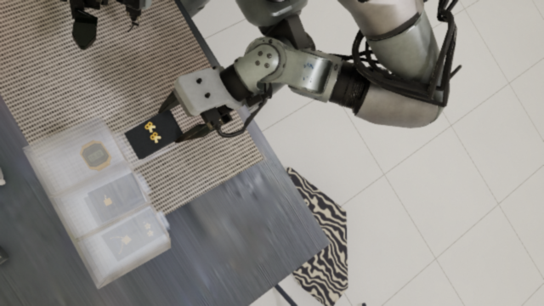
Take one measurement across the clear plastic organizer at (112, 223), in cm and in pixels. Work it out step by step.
Real span ≈ 18.4 cm
Opposite edges: (86, 120), (158, 254)
Span in pixels = √((158 − 86)² + (254 − 120)²) = 152 px
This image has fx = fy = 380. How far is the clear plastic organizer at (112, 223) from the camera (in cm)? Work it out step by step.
Distance from the camera = focal length × real span ÷ span in pixels = 380 × 18.4 ÷ 152 = 46.0 cm
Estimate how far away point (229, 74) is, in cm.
49.2
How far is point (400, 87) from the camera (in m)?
0.428
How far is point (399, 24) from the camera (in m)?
0.374
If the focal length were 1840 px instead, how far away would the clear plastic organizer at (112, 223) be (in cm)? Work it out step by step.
Distance from the camera = focal length × real span ÷ span in pixels = 1840 × 18.4 ÷ 152 = 222.7 cm
